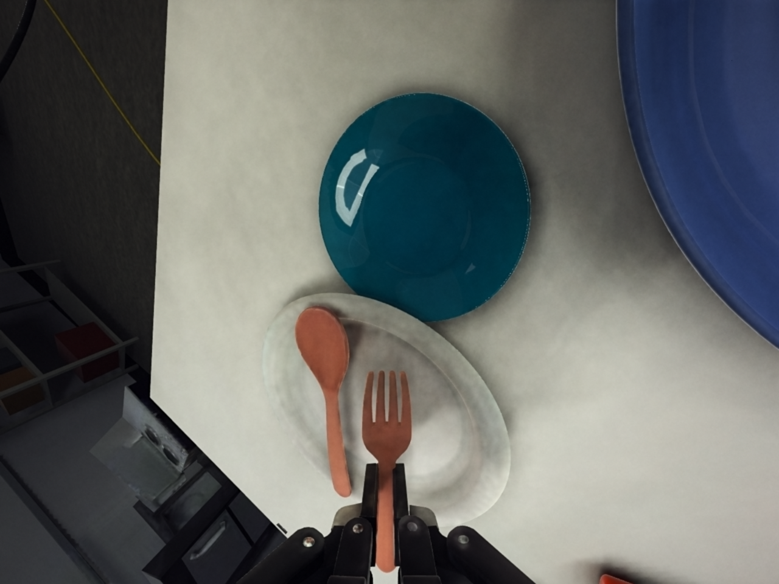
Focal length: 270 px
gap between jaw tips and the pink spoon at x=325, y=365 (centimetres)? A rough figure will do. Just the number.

7

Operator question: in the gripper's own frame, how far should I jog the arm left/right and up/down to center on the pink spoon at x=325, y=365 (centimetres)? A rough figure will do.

left by 4, up by 6

